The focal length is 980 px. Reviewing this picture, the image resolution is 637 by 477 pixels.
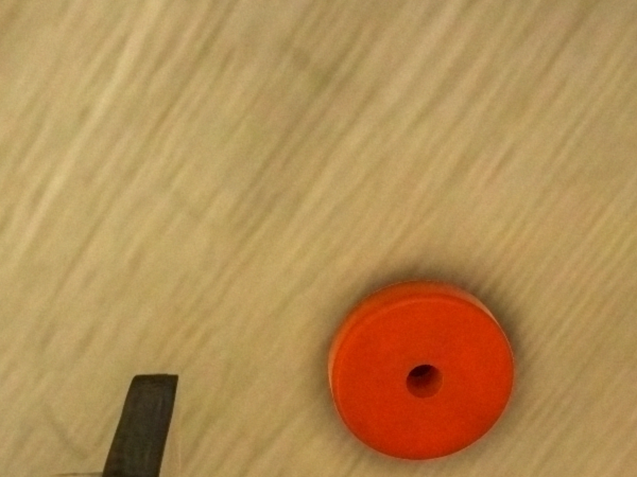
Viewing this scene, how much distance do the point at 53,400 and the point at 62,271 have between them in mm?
29

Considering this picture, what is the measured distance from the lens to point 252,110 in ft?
0.620

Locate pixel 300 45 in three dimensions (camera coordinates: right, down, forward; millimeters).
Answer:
(-3, -37, 186)

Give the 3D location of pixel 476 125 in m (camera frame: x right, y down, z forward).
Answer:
(0.031, -0.022, 0.194)

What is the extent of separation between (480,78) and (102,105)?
0.073 metres

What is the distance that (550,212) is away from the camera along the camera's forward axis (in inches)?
7.91

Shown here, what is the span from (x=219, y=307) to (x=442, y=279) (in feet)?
0.152

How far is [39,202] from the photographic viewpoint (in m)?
0.191

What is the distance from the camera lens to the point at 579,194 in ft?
0.657

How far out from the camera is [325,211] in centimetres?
19.7

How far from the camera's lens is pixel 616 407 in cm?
21.6

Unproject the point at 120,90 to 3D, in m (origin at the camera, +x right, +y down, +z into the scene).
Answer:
(-0.038, -0.028, 0.186)

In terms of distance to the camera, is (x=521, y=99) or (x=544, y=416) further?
(x=544, y=416)

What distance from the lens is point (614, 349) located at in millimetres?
212

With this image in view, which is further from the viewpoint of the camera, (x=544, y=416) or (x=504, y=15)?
(x=544, y=416)

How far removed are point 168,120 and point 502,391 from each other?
0.087 m

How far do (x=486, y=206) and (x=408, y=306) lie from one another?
26 millimetres

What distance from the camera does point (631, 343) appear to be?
8.34 inches

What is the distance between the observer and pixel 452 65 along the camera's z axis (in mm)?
190

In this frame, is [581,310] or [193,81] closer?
[193,81]
